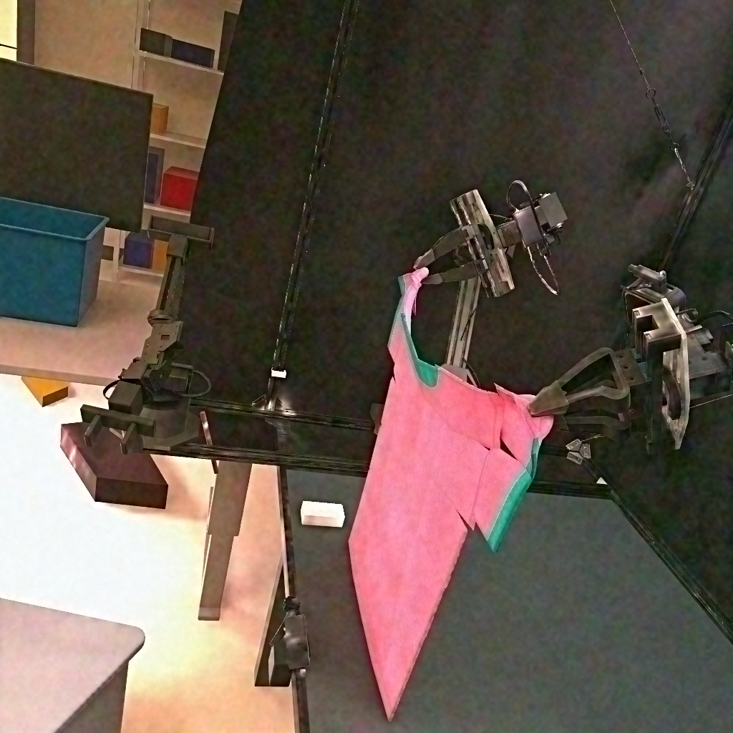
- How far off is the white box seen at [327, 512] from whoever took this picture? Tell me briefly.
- The camera is 1.02 metres from the white box seen at [327, 512].
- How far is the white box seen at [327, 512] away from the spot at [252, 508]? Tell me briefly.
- I get 1.26 metres.
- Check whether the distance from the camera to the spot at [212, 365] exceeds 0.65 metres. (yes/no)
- Yes
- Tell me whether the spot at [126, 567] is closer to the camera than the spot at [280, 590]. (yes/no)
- No
